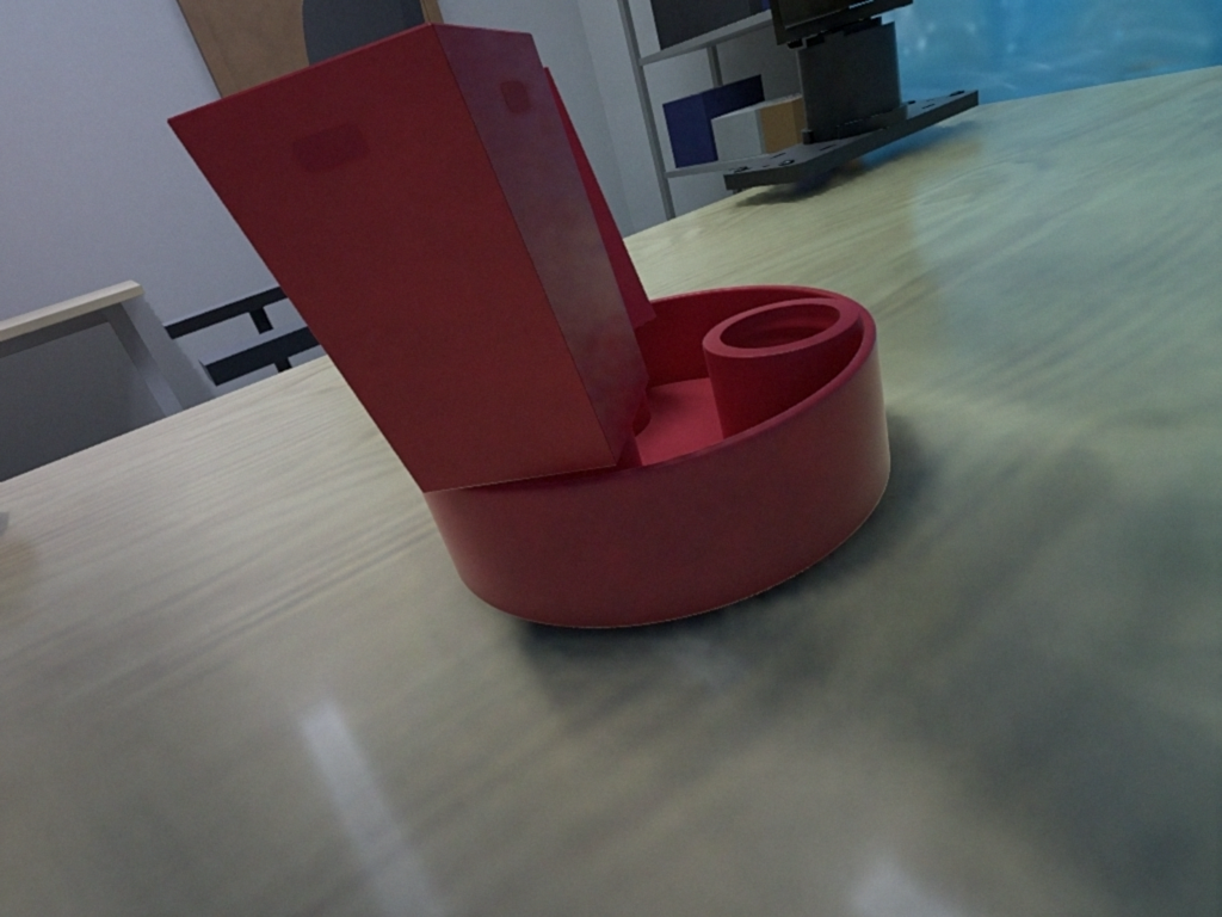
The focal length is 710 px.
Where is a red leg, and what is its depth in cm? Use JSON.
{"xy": [469, 210], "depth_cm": 8.4}
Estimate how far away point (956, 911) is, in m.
0.071
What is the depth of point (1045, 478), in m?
0.129
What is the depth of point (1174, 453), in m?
0.125
